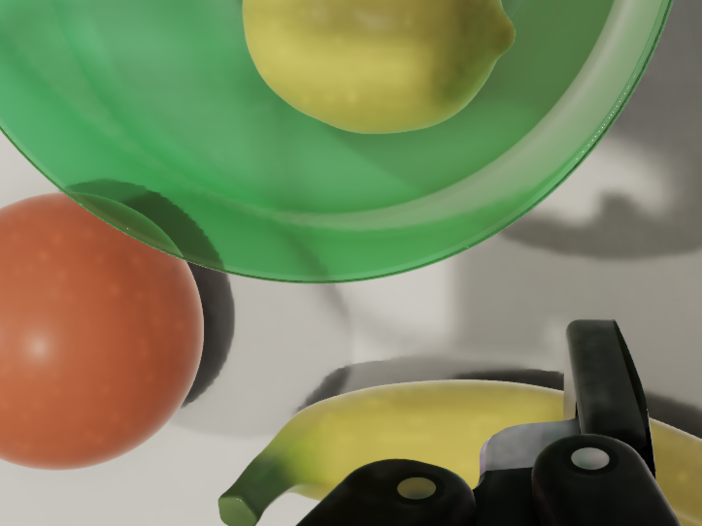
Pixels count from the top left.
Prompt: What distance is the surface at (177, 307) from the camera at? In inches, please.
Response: About 11.8in.

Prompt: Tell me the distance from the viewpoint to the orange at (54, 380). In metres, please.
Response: About 0.282m.

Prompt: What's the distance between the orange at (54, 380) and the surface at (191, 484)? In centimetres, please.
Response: About 9.3cm.

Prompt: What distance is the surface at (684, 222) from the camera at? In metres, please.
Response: About 0.303m.

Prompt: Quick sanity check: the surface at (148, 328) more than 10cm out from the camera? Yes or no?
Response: Yes.

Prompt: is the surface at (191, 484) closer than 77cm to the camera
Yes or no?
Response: Yes.

